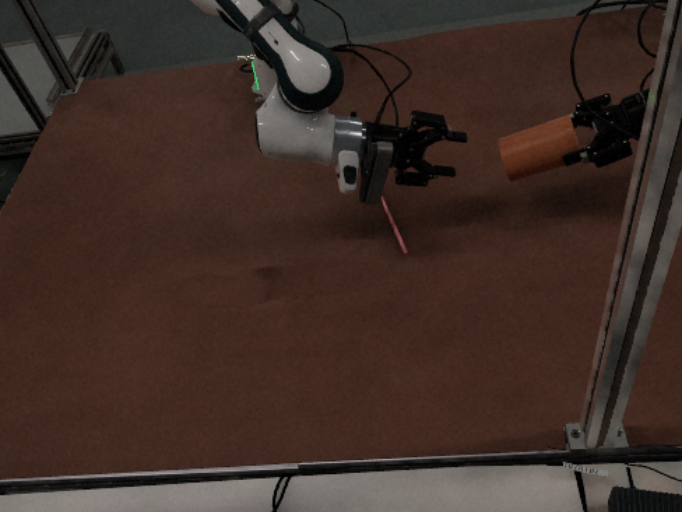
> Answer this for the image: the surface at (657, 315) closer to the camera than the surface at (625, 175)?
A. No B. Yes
B
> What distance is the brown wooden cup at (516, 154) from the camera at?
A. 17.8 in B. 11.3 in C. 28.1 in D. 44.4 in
D
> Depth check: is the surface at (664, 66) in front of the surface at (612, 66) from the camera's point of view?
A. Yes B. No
A
